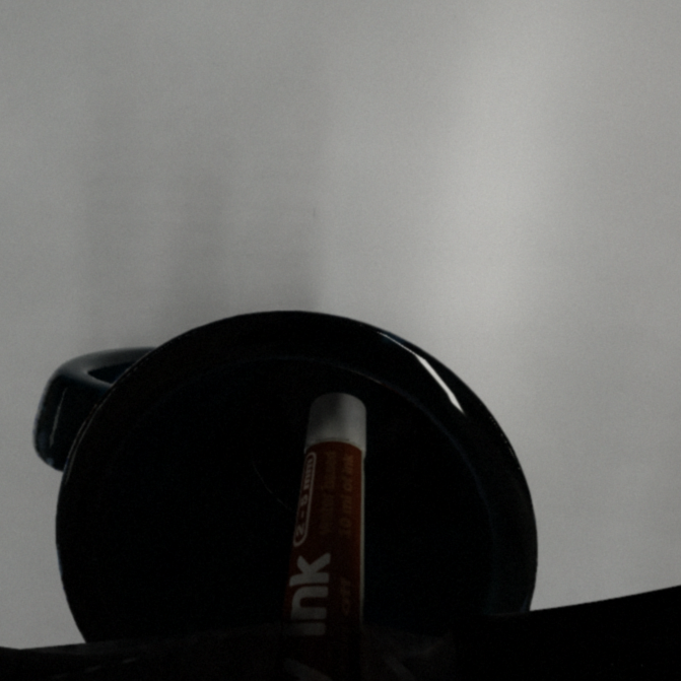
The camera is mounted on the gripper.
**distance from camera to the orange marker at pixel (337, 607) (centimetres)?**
It's 6.4 cm away.

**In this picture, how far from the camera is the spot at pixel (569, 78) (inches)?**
It's 5.7 in away.

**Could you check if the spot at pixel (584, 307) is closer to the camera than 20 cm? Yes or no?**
yes

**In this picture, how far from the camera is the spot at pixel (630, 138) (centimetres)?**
14.4 cm.

